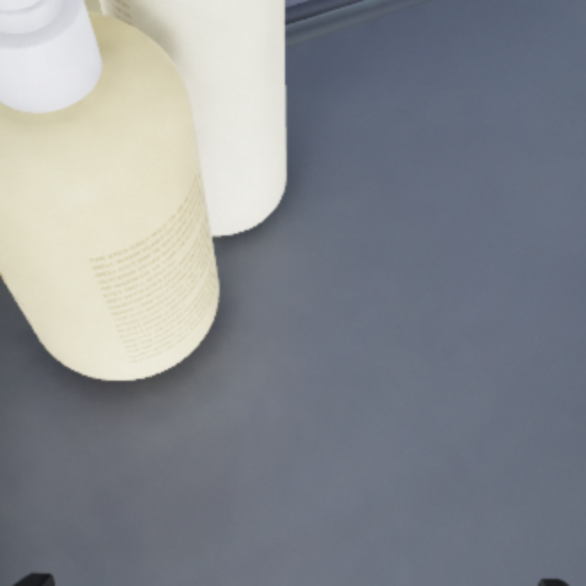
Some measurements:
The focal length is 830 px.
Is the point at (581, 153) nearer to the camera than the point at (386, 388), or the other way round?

The point at (386, 388).

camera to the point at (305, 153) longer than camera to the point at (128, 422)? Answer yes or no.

Yes.

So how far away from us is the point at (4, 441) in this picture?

Approx. 0.30 m.

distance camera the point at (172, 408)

Approx. 0.31 m.

